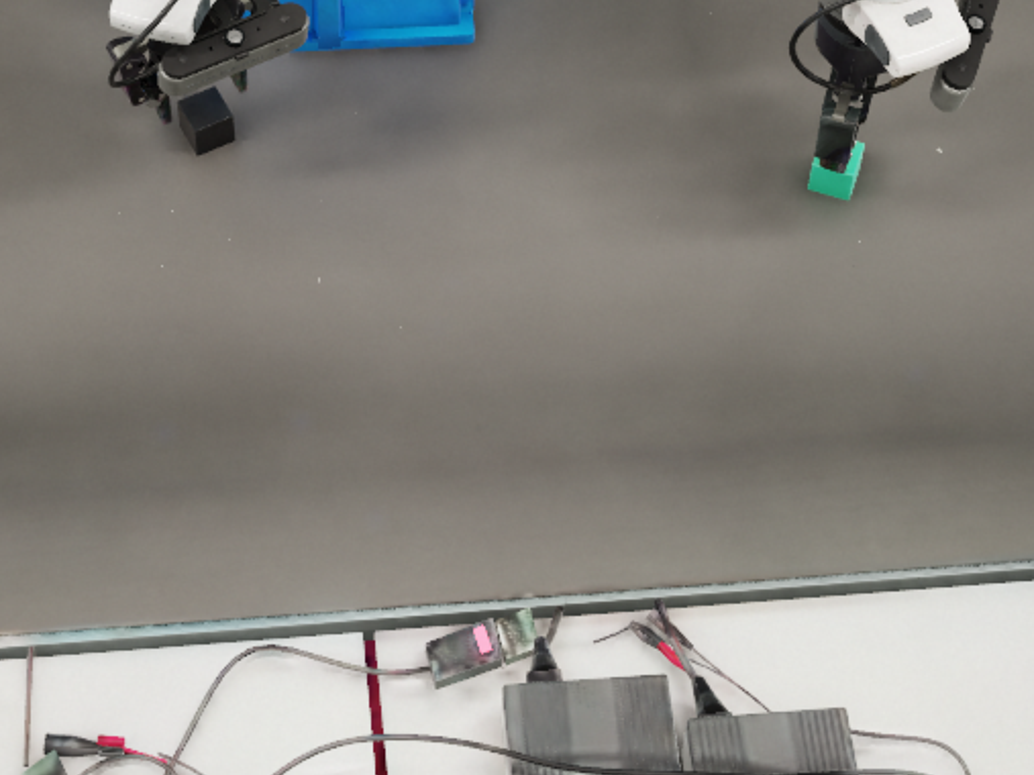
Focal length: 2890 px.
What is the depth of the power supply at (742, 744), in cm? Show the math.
Physical size ≈ 12.1 cm
Endpoints: (681, 748), (852, 737)
Apparent size = √((852 − 681)² + (748 − 737)²) = 171 px
Distance from the camera = focal length × physical size / apparent size = 2890 × 12.1 / 171 = 204.5 cm
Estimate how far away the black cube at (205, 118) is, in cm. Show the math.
Physical size ≈ 4.9 cm
Endpoints: (195, 94), (217, 148)
Apparent size = √((217 − 195)² + (148 − 94)²) = 58 px
Distance from the camera = focal length × physical size / apparent size = 2890 × 4.9 / 58 = 244.2 cm
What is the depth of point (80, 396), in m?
2.250
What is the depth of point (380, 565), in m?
2.167
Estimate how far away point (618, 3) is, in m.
2.476
